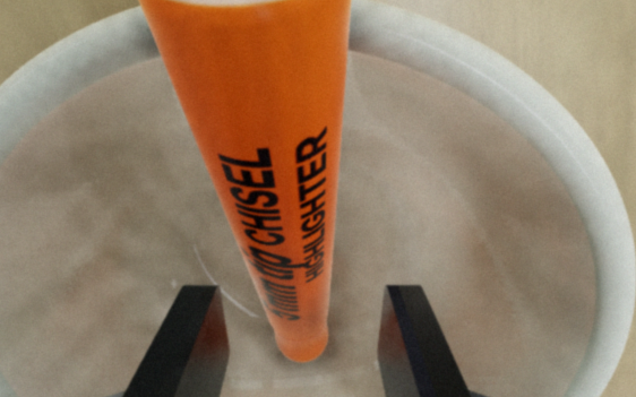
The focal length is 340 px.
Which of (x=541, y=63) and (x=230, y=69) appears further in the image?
(x=541, y=63)

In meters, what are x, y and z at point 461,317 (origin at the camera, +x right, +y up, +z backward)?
(0.043, -0.036, -0.103)

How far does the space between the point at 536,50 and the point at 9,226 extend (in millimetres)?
136

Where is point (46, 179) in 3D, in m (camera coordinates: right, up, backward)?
(-0.052, 0.004, -0.066)

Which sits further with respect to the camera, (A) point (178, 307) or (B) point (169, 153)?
(B) point (169, 153)

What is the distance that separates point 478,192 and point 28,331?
110 mm

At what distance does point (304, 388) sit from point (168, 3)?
0.414 ft

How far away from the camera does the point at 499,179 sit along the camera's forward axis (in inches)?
2.89

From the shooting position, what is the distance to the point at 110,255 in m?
0.096

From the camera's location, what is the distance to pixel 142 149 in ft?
0.277

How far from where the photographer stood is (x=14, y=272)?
0.070 metres

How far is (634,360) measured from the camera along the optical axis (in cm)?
15.2

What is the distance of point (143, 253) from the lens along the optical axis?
4.12 inches

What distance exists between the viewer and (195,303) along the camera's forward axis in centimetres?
6.7

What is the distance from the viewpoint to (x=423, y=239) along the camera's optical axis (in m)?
0.109

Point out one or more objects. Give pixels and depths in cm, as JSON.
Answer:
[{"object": "orange marker", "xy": [286, 129], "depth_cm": 3.2}]

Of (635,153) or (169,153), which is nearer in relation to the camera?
(169,153)
